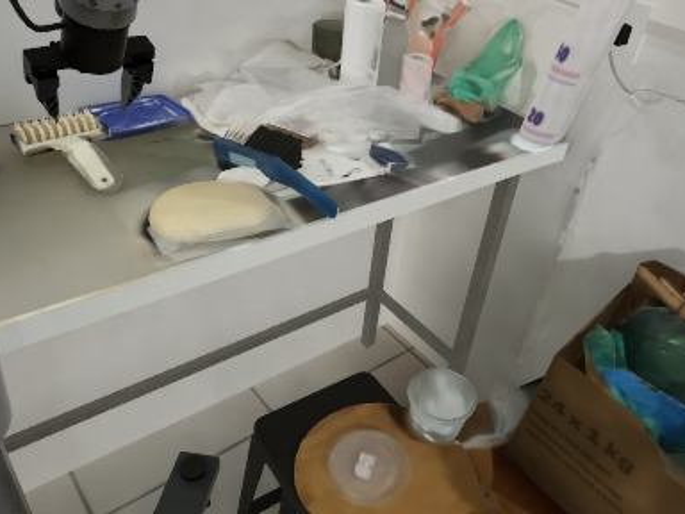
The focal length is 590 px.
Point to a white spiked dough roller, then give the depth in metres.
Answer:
[86,156], 0.801 metres

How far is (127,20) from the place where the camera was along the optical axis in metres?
0.631

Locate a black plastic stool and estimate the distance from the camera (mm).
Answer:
[286, 423], 1047 mm

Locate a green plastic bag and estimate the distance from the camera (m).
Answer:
[495,86], 1.130 m

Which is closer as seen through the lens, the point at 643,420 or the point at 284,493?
the point at 643,420

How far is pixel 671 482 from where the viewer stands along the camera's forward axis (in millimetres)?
759

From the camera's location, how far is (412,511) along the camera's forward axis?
3.014 ft

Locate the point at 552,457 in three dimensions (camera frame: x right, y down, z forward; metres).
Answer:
(0.336, 0.322, 0.933)

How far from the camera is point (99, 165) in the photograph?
795 millimetres

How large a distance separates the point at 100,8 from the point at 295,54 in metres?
0.504

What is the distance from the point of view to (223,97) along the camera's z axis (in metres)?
0.968

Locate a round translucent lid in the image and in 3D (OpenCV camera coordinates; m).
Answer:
(363, 472), at (0.034, 0.352, 0.966)

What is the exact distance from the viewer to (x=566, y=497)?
0.936m

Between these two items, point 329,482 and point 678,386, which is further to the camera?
point 329,482

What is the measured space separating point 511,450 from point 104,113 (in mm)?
884

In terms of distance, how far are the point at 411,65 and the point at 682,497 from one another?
0.780 m

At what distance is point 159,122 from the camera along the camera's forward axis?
94.1 cm

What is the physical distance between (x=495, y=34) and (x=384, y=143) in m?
0.429

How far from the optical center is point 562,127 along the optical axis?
99.2 cm

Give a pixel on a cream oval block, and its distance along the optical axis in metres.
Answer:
[232, 209], 0.726 metres

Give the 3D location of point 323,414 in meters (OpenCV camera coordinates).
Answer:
(-0.033, 0.285, 1.068)

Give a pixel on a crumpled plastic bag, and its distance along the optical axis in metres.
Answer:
[380, 106], 0.949 metres
